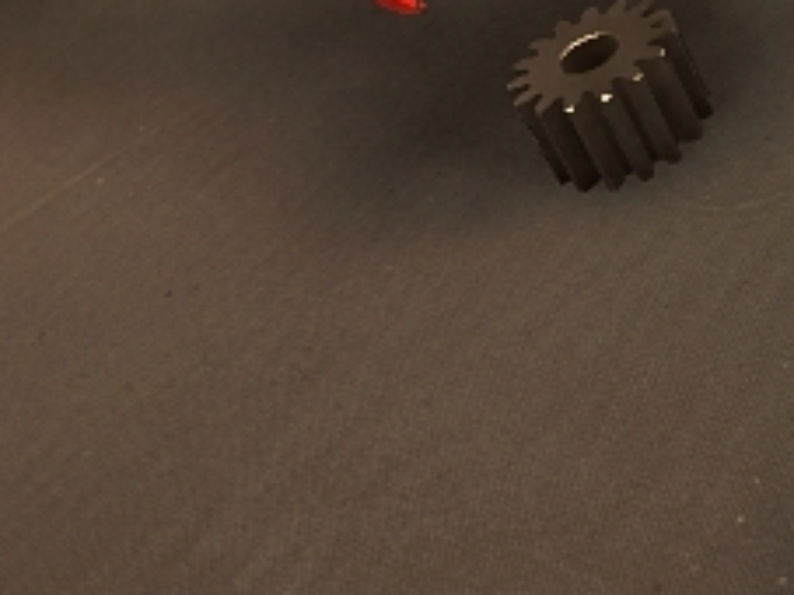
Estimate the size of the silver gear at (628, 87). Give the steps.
Real size ≈ 4.1 cm
Endpoints: (533, 136), (692, 56)
Size in pixels = √((692 − 533)² + (136 − 56)²) = 178 px
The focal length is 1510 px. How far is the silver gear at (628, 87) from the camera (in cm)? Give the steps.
Depth = focal length × real size / size in pixels = 1510 × 4.1 / 178 = 34.8 cm
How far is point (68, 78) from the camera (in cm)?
57.4
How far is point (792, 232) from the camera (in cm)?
31.2
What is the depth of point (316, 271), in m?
0.39
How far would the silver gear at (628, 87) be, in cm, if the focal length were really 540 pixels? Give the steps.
Depth = focal length × real size / size in pixels = 540 × 4.1 / 178 = 12.4 cm
